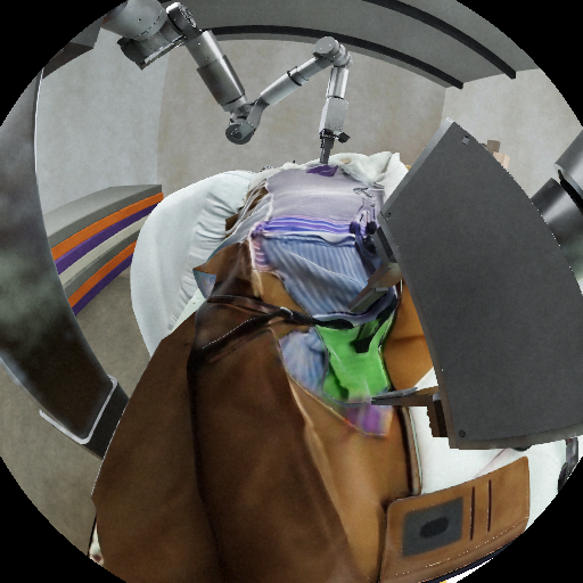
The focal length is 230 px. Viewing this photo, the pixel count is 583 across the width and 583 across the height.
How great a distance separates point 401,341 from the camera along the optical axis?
0.732 feet

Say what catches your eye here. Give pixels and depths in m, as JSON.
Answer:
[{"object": "black cord", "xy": [235, 301], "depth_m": 0.191}, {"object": "green cloth scrap", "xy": [353, 385], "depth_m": 0.178}]

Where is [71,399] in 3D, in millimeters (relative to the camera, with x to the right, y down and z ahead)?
(-339, 166, 210)

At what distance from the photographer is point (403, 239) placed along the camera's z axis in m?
0.12

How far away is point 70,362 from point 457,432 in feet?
1.44

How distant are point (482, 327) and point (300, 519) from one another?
0.14m

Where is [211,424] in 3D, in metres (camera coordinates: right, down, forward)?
(-0.054, 0.090, 0.131)

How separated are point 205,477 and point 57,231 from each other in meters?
1.83

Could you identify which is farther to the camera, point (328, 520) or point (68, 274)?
point (68, 274)

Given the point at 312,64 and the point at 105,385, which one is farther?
the point at 312,64

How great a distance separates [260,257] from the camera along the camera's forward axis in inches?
9.51

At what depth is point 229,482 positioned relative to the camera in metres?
0.10

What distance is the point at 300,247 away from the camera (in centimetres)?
25.5

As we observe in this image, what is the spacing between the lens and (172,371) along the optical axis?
8.74 inches

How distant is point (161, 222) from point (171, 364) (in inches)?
18.23

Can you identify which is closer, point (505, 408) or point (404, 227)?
point (505, 408)

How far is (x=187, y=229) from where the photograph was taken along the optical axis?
0.65m

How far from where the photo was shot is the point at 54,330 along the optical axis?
0.19 m
